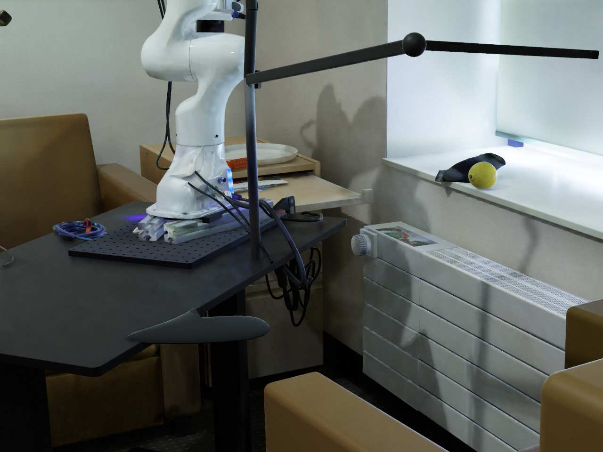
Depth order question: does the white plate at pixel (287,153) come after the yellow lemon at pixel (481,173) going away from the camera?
Yep.
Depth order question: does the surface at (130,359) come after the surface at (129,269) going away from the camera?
Yep.
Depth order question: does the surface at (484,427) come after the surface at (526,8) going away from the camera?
Nope.
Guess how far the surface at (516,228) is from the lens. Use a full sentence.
In camera coordinates, the surface at (516,228) has a depth of 2.59m.
